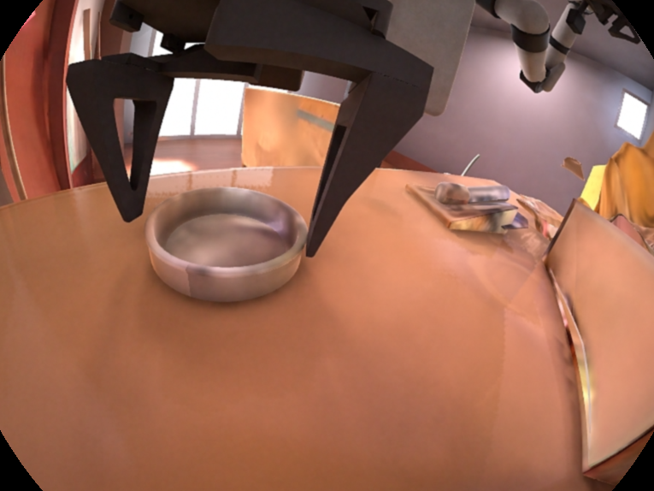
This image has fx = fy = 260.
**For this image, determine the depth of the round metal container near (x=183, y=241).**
12 cm.

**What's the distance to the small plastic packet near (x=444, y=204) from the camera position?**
25 cm.

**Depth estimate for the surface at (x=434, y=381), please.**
9 cm.

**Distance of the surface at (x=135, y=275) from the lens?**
9 cm.

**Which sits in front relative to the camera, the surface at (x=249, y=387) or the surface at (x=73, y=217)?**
The surface at (x=249, y=387).

